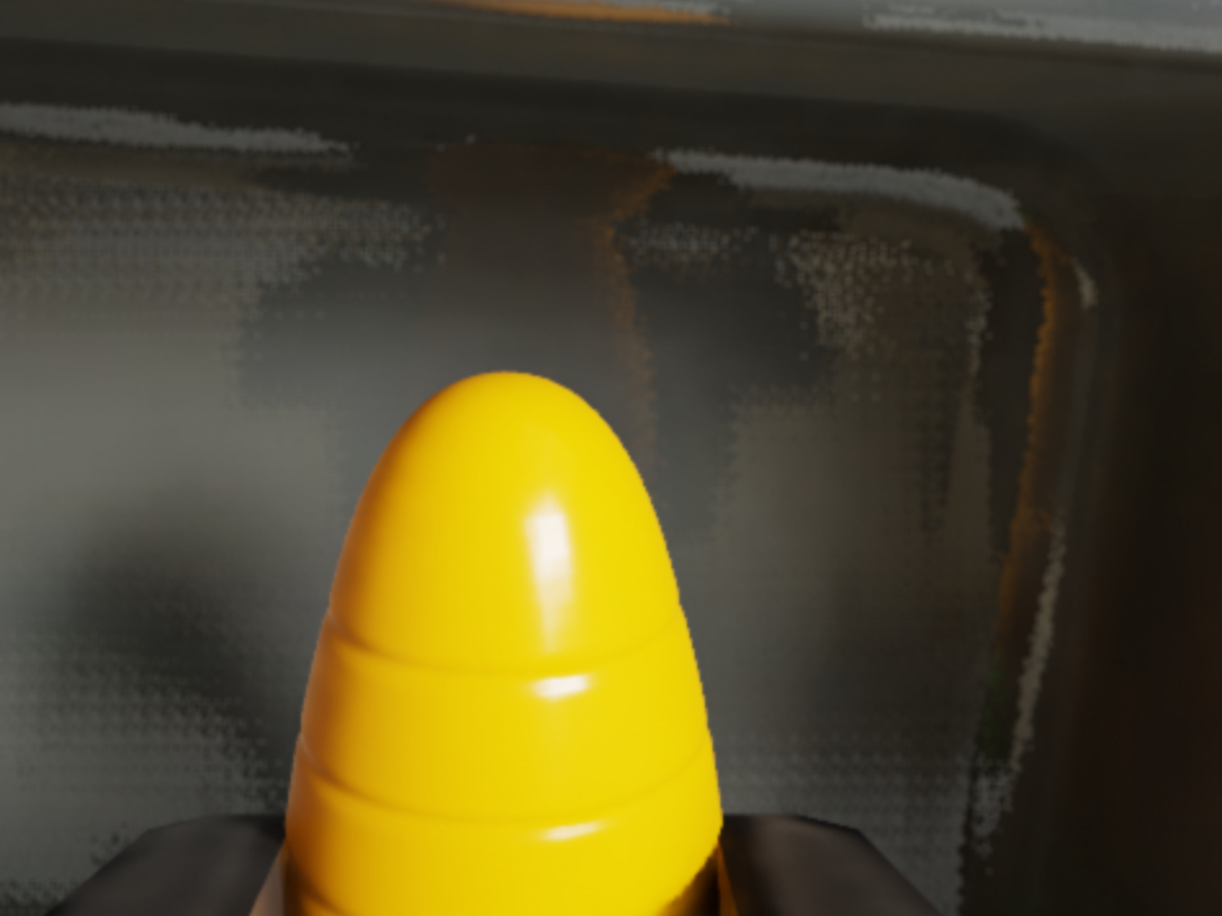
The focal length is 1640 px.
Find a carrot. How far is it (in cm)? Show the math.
Position in the image: (546, 798)
Edge pixels: (293, 767), (714, 770)
Apparent size = sqrt((714 - 293)^2 + (770 - 767)^2) = 421 px
True size ≈ 3.2 cm
Distance = focal length * true size / apparent size = 1640 * 3.2 / 421 = 12.5 cm
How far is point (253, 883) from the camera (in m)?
0.117
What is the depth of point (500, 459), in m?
0.117
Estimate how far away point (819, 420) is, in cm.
17.9
